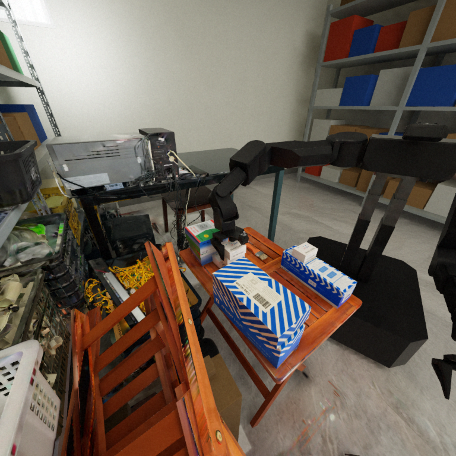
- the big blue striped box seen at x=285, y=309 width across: 13.2 centimeters
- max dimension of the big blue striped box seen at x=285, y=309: 25.2 centimeters
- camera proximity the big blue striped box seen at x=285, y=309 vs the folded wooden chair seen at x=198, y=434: the folded wooden chair
